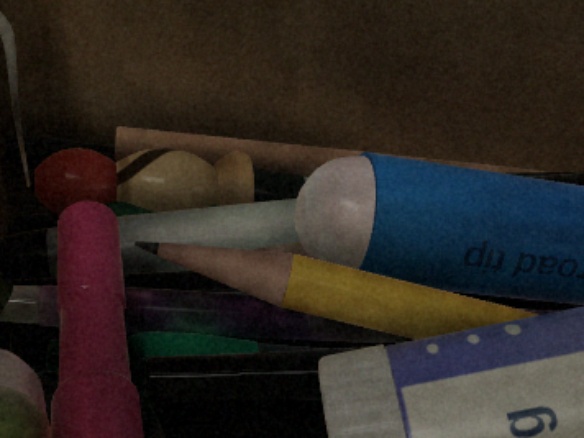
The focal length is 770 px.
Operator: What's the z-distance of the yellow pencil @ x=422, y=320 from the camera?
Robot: About 92 millimetres.
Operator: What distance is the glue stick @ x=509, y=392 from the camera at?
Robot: About 75 millimetres.
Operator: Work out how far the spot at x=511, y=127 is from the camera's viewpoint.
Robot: About 191 millimetres.
